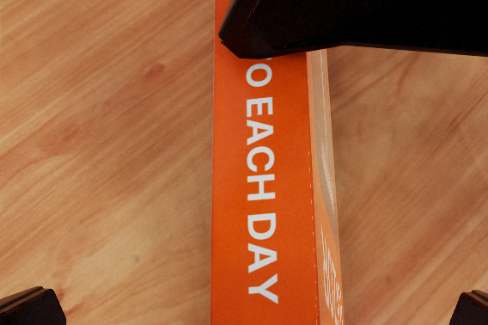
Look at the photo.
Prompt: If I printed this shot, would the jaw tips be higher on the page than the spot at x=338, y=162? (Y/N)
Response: N.

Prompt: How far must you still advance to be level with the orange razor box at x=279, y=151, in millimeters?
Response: 41 mm along the approach axis.

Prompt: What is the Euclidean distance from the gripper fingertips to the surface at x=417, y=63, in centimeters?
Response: 18.7 cm.

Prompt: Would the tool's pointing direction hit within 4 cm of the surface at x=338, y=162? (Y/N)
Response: N.

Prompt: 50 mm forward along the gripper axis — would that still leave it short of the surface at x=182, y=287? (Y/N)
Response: Y.

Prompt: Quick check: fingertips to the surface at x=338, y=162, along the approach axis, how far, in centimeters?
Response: That'd be 12.3 cm.

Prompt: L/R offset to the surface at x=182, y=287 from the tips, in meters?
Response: Approximately 0.032 m left.

